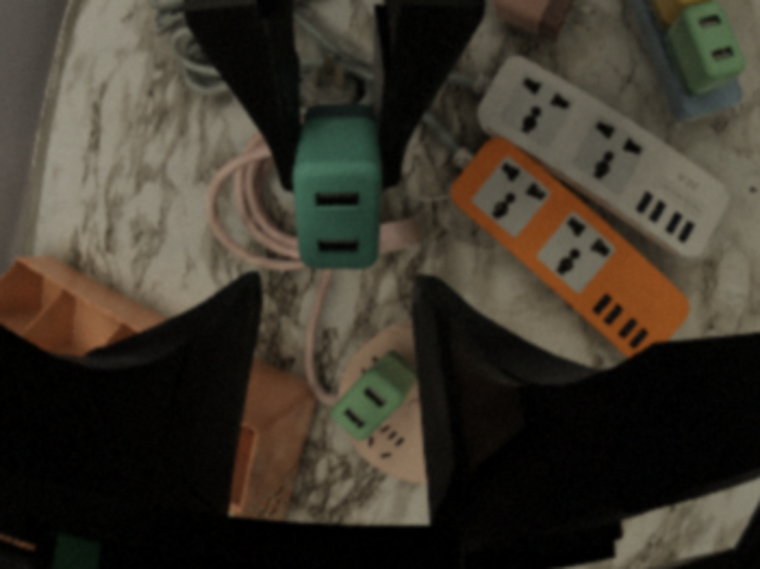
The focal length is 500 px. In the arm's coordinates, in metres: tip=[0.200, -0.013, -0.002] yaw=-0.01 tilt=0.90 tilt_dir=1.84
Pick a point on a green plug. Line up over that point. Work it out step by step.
Green plug: at (372, 400)
Where the gripper would land: (364, 264)
Offset right in the image ≈ -0.023 m
Offset up in the image ≈ -0.083 m
Image right, in the arm's axes = (cos(yaw), sin(yaw)) = (cos(-0.01), sin(-0.01)) = (1.000, -0.010)
Image up, in the arm's axes = (-sin(yaw), cos(yaw)) = (0.010, 1.000)
Move = offset right · image right + offset up · image up = -0.023 · (1.000, -0.010) + (-0.083) · (0.010, 1.000) = (-0.024, -0.083) m
New position = tip + move = (0.200, -0.013) + (-0.024, -0.083) = (0.176, -0.096) m
Length of the move = √((-0.024)² + (-0.083)²) = 0.086 m
Already lined up (within 0.02 m)? 0.086 ≥ 0.02, so no
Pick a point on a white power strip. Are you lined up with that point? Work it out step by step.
White power strip: at (570, 137)
Where the gripper would land: (364, 264)
Offset right in the image ≈ 0.078 m
Offset up in the image ≈ 0.062 m
Image right, in the arm's axes = (cos(yaw), sin(yaw)) = (cos(-0.01), sin(-0.01)) = (1.000, -0.010)
Image up, in the arm's axes = (-sin(yaw), cos(yaw)) = (0.010, 1.000)
Move = offset right · image right + offset up · image up = 0.078 · (1.000, -0.010) + 0.062 · (0.010, 1.000) = (0.079, 0.061) m
New position = tip + move = (0.200, -0.013) + (0.079, 0.061) = (0.279, 0.048) m
Length of the move = √(0.079² + 0.061²) = 0.100 m
Lined up (within 0.02 m)? 0.100 ≥ 0.02, so no
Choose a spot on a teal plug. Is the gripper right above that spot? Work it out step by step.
Teal plug: at (335, 218)
Where the gripper would land: (364, 264)
Offset right in the image ≈ -0.005 m
Offset up in the image ≈ 0.015 m
Image right, in the arm's axes = (cos(yaw), sin(yaw)) = (cos(-0.01), sin(-0.01)) = (1.000, -0.010)
Image up, in the arm's axes = (-sin(yaw), cos(yaw)) = (0.010, 1.000)
Move = offset right · image right + offset up · image up = -0.005 · (1.000, -0.010) + 0.015 · (0.010, 1.000) = (-0.005, 0.015) m
New position = tip + move = (0.200, -0.013) + (-0.005, 0.015) = (0.195, 0.002) m
Length of the move = √((-0.005)² + 0.015²) = 0.016 m
Lined up (within 0.02 m)? 0.016 < 0.02, so yes
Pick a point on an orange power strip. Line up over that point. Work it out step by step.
Orange power strip: at (652, 302)
Where the gripper would land: (364, 264)
Offset right in the image ≈ 0.130 m
Offset up in the image ≈ -0.031 m
Image right, in the arm's axes = (cos(yaw), sin(yaw)) = (cos(-0.01), sin(-0.01)) = (1.000, -0.010)
Image up, in the arm's axes = (-sin(yaw), cos(yaw)) = (0.010, 1.000)
Move = offset right · image right + offset up · image up = 0.130 · (1.000, -0.010) + (-0.031) · (0.010, 1.000) = (0.130, -0.032) m
New position = tip + move = (0.200, -0.013) + (0.130, -0.032) = (0.330, -0.045) m
Length of the move = √(0.130² + (-0.032)²) = 0.134 m
Already lined up (within 0.02 m)? 0.134 ≥ 0.02, so no
